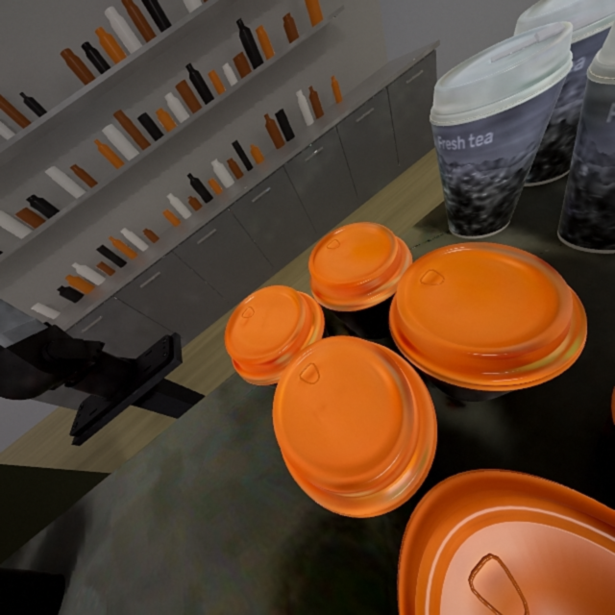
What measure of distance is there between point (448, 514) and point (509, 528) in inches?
0.62

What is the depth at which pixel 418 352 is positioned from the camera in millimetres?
124

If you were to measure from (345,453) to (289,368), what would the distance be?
0.172 ft

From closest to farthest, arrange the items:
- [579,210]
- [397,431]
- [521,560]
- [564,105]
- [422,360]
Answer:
1. [521,560]
2. [397,431]
3. [422,360]
4. [579,210]
5. [564,105]

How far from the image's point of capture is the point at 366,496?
9.7cm

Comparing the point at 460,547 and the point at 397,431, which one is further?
the point at 397,431

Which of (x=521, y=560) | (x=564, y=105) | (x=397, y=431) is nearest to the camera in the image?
(x=521, y=560)

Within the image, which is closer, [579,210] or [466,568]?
[466,568]

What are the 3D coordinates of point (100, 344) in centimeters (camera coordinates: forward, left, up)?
(34.6, 32.4, -5.8)

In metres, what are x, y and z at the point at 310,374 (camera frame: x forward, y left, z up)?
(0.128, -0.002, -0.039)

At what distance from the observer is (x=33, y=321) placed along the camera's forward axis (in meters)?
0.290

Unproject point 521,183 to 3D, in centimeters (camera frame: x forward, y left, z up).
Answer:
(20.4, -19.8, 11.5)

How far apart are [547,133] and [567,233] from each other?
0.359 ft

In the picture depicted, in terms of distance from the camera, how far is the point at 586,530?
6.0 cm

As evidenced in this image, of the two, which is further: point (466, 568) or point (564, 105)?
point (564, 105)

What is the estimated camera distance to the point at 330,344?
0.134 meters

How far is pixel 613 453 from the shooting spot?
0.306ft

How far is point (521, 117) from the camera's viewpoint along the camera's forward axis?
160 millimetres

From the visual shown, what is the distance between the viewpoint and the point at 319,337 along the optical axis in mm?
168

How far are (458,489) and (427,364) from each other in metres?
0.052

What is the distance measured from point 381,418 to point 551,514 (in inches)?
2.10

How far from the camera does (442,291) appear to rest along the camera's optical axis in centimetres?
12.4

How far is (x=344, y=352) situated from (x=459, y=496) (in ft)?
0.241
